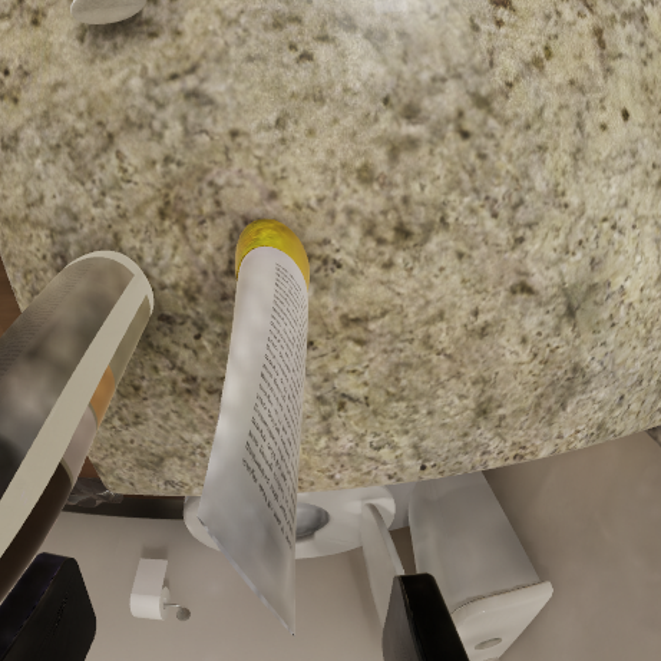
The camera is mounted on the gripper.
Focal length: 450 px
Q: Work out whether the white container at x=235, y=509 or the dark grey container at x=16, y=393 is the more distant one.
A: The dark grey container is further away.
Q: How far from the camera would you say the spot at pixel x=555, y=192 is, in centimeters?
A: I'd estimate 21.0 centimeters.
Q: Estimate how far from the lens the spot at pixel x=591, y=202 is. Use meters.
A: It's about 0.215 meters away.
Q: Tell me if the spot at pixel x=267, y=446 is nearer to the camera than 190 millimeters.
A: yep
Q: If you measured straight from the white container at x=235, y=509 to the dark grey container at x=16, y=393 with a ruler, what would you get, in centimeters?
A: Just about 8.6 centimeters.
